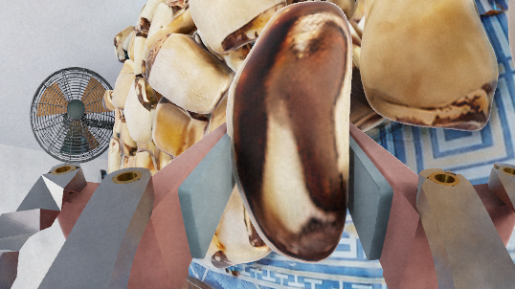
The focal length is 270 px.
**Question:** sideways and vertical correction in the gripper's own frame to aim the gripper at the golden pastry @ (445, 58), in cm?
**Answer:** 10.6 cm right and 4.3 cm up.

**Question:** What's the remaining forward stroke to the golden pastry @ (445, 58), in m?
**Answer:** Roughly 0.054 m.

